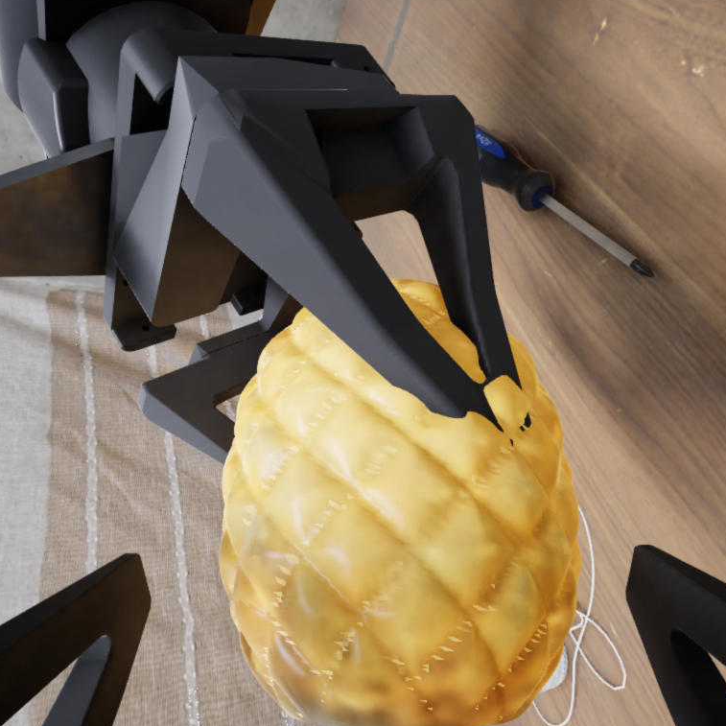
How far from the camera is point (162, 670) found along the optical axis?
1.915 feet

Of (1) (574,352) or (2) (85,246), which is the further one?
(1) (574,352)

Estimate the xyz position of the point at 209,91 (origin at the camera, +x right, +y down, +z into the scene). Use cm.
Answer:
(-2.4, -4.2, 7.6)

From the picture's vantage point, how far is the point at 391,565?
0.268ft

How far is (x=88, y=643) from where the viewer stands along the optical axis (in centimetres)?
8.2

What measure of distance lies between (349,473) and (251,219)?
4.8cm

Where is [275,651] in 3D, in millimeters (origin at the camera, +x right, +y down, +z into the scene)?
(-16, 52, 88)

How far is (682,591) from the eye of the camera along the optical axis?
0.265 feet

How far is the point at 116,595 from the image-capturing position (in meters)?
0.09

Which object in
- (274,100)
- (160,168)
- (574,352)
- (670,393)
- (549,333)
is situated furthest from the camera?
(549,333)

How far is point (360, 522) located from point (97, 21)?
140mm

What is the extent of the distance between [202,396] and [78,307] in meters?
0.90

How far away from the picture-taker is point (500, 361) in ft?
0.33

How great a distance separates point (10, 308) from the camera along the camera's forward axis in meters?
0.87

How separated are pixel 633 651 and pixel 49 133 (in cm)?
36.4

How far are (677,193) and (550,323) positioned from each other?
111mm

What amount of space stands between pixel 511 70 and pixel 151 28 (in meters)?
0.38

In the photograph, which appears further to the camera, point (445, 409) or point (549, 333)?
point (549, 333)

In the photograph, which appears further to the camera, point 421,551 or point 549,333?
point 549,333

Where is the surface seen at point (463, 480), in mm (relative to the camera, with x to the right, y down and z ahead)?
(18, 21, 88)

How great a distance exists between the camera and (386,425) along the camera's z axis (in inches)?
3.54

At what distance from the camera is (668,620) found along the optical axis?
3.34 inches

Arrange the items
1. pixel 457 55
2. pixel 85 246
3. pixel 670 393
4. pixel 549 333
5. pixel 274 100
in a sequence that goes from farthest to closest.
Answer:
pixel 457 55, pixel 549 333, pixel 670 393, pixel 85 246, pixel 274 100
